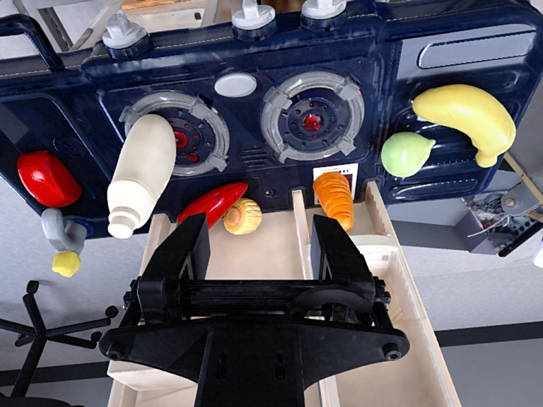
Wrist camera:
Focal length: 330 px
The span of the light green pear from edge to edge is 3.4 centimeters.
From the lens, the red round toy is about 29.8 centimeters away.
